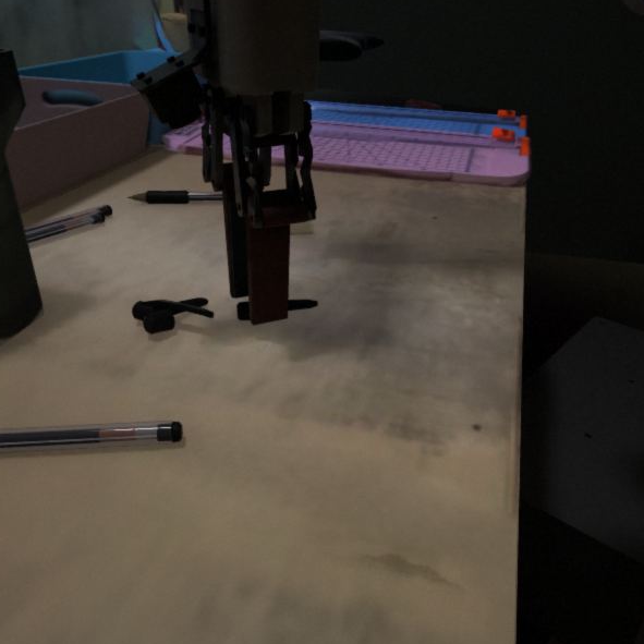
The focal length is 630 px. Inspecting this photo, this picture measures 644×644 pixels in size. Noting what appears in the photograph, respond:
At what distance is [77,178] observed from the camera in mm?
598

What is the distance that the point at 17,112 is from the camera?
31.4 cm

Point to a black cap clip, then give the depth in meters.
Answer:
[154, 319], 0.341 meters

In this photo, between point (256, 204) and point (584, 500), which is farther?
point (584, 500)

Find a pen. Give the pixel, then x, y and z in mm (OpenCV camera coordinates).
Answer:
[187, 197], at (-115, -107, 541)

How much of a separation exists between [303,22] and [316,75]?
0.91 inches

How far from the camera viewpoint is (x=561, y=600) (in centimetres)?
80.2

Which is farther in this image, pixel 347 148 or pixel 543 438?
pixel 543 438

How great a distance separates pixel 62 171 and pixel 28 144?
0.186 feet

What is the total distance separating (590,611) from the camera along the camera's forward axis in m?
0.777

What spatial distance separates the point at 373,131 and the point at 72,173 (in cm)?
33.6

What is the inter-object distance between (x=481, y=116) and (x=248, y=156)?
652mm

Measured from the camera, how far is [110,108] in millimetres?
612

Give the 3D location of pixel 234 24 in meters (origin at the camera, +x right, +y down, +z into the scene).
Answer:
(-0.035, -0.121, 0.254)

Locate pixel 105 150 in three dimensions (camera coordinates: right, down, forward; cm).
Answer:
(-21.7, -17.1, 62.7)

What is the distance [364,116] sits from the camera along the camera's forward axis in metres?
0.855

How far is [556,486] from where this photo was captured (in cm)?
80.9

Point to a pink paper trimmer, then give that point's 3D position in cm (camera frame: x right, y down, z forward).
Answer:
(469,158), at (15.5, -17.2, 66.0)

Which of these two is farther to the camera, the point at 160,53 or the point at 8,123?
the point at 160,53

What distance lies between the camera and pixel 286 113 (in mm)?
283
